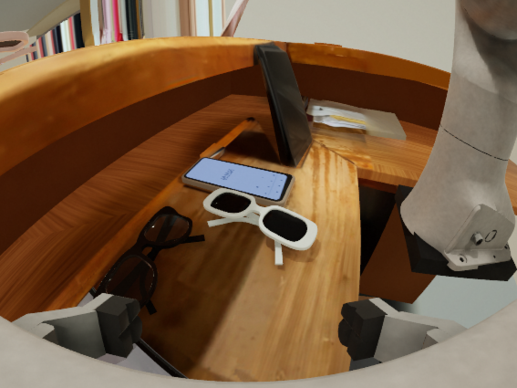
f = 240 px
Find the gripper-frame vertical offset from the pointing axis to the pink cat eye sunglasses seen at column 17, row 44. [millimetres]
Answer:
In the gripper's frame, the vertical correction needed to align with the pink cat eye sunglasses seen at column 17, row 44 is 163 millimetres up.
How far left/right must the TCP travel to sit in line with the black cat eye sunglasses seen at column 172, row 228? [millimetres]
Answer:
Roughly 81 millimetres left for the black cat eye sunglasses seen at column 172, row 228.
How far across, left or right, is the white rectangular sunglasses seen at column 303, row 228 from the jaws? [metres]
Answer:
About 0.076 metres right.
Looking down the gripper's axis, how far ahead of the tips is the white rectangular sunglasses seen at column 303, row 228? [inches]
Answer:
About 7.8 inches, forward only.
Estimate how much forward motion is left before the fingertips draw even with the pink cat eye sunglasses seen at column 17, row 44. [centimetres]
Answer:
About 2.0 centimetres, forward only.
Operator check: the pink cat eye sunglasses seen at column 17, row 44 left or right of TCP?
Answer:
Going by the photo, left.
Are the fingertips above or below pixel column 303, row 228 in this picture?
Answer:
In the picture, the fingertips are below pixel column 303, row 228.
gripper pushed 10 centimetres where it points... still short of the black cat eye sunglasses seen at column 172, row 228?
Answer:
Yes
